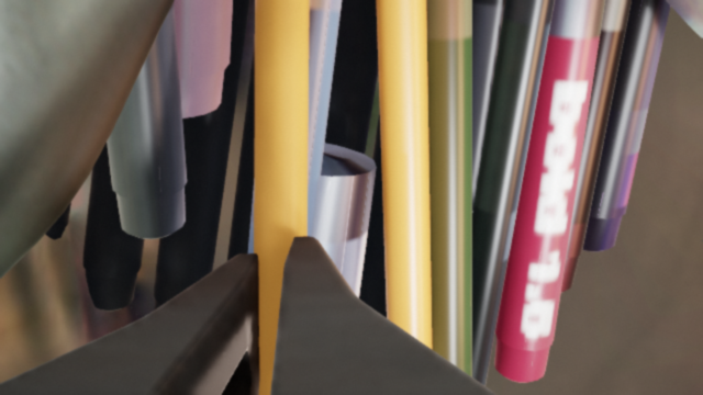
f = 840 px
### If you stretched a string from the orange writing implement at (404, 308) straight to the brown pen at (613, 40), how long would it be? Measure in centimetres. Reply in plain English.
About 5.4 centimeters, straight-line.

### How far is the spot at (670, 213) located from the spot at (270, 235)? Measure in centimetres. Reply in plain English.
Close to 9.5 centimeters.

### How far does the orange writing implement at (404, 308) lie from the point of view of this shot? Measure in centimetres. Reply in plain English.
About 13.6 centimeters from the camera.

